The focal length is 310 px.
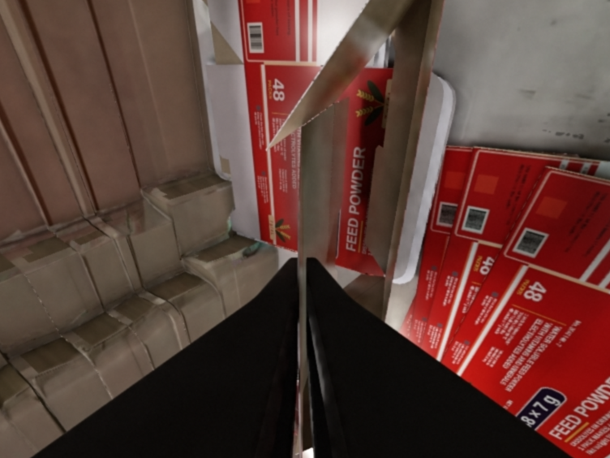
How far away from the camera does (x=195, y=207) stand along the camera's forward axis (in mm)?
403

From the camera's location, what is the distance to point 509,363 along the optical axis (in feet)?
1.110

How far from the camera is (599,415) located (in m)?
0.311

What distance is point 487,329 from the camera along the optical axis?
33.4cm

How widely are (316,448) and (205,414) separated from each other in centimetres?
4.8

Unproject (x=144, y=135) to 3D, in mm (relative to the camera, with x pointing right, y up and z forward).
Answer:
(-193, 112, 374)

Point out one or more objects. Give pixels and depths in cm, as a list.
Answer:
- flattened red box [471,250]: 31.0 cm
- open cardboard box [415,24]: 21.0 cm

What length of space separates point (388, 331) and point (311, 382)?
37 millimetres

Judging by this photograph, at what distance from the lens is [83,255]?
1.005 ft

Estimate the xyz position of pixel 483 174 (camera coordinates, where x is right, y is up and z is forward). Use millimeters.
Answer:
(157, 48, 276)

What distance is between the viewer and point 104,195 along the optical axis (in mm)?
352

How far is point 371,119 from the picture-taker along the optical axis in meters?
0.295

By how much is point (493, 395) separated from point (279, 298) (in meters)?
0.426

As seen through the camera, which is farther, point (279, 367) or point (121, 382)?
point (121, 382)

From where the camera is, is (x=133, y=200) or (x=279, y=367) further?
(x=133, y=200)

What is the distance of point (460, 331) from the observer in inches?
13.88

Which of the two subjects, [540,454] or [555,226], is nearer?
[540,454]

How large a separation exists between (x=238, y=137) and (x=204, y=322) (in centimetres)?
23.5
